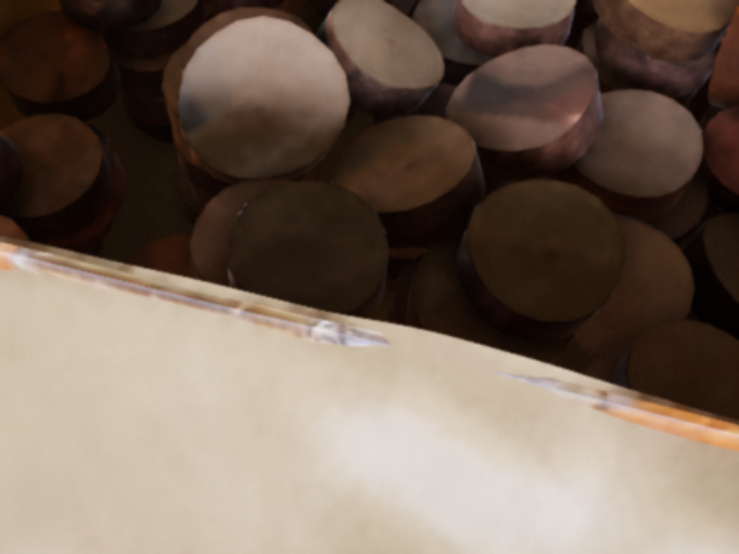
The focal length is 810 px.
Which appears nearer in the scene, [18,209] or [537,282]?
[537,282]

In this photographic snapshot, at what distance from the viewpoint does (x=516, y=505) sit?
188mm

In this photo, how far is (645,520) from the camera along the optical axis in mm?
191

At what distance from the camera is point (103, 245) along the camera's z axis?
1.382 ft

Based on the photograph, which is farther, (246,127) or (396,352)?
(246,127)

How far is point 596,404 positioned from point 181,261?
0.205m

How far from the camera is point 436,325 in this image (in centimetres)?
28.5

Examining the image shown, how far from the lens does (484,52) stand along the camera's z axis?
14.93 inches

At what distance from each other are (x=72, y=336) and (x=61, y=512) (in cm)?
4.2

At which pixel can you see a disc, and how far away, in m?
(539, 267), 0.278 m

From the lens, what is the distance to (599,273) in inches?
11.00

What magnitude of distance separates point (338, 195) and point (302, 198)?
0.042 ft

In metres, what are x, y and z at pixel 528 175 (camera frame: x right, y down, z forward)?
(0.064, -0.041, 0.324)

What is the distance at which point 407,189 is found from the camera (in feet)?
0.975

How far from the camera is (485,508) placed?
19.0 centimetres

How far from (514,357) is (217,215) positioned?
0.146 metres

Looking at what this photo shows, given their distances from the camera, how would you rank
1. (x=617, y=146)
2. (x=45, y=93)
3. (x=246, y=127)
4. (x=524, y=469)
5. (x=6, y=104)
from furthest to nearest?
(x=6, y=104)
(x=45, y=93)
(x=617, y=146)
(x=246, y=127)
(x=524, y=469)

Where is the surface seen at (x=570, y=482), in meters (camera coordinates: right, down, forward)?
(0.047, 0.048, 0.189)
